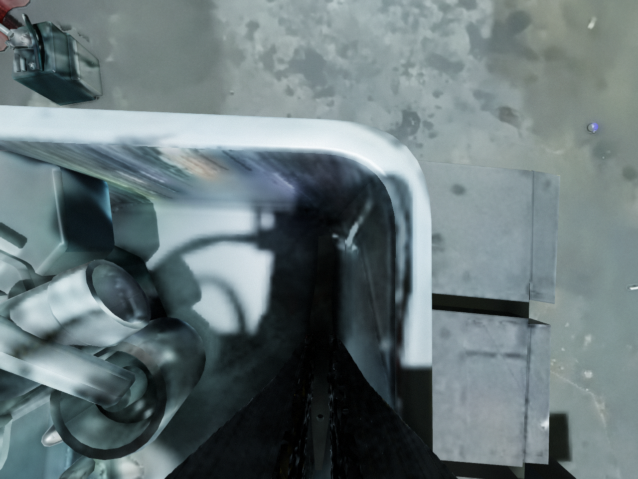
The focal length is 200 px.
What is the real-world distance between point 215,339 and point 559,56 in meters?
0.82

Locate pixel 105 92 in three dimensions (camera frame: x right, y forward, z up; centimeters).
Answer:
(-45.7, 42.7, 31.6)

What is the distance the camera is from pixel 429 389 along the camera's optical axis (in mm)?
63

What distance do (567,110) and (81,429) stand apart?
2.662ft

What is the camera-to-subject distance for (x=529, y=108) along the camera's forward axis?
1.435ft

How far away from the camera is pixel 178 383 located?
0.07m

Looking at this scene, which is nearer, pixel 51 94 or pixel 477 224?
pixel 477 224

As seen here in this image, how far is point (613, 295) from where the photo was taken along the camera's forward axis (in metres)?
0.42

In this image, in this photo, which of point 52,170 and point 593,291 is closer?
point 52,170

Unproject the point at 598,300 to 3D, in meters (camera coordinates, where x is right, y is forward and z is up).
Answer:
(0.587, 0.418, -0.127)

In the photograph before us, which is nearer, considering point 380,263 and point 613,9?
point 380,263

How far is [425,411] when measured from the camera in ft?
0.20

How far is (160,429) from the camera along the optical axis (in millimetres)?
71

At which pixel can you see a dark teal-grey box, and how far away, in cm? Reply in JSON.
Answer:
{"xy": [56, 80], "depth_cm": 37.2}

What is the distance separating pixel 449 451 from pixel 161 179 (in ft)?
0.63

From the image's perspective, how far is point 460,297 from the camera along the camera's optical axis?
121mm

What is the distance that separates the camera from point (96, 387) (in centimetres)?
5.2

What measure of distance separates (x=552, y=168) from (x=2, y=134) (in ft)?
2.36
